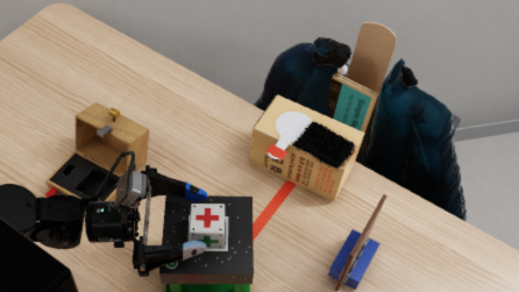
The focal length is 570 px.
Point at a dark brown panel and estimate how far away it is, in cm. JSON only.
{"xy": [377, 211], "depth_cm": 85.8}
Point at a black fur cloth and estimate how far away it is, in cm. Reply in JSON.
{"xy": [320, 149], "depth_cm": 93.9}
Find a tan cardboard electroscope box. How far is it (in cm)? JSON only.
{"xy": [326, 179], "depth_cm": 97.7}
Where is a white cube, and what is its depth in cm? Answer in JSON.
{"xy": [203, 228], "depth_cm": 77.8}
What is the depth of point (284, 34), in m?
1.492
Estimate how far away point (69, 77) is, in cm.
112.6
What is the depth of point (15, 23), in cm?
126.7
